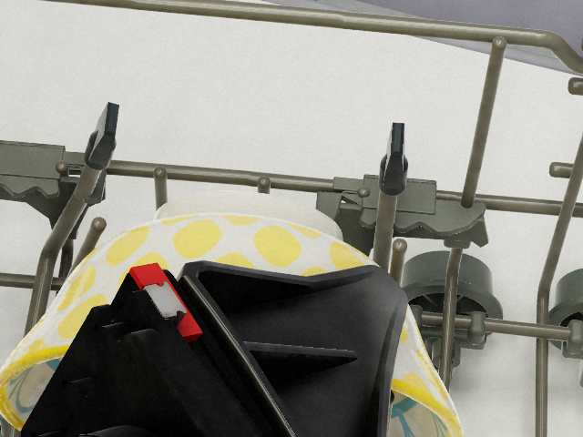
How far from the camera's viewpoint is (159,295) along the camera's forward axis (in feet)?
1.655

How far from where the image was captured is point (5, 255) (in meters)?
0.753

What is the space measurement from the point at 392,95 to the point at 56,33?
0.117 m

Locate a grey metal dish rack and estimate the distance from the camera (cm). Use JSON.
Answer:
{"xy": [382, 215], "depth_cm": 66.0}

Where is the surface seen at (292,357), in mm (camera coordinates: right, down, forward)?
(0, 32, 532)

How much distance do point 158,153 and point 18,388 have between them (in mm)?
173

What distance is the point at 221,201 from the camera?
0.608m

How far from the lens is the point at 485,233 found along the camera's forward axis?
67.6 centimetres

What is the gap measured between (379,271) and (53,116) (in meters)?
0.230

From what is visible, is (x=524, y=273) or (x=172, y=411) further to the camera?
(x=524, y=273)

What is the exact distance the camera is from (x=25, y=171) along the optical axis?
2.199ft

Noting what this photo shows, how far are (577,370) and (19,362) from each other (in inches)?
8.79

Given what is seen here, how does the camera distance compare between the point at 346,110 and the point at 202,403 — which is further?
the point at 346,110

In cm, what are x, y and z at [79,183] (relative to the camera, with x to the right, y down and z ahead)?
(-6.0, -1.0, 66.3)

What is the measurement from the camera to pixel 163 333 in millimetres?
497

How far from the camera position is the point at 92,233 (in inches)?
24.37

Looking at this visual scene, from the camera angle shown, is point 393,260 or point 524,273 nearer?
point 393,260

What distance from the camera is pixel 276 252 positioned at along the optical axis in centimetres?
58.0
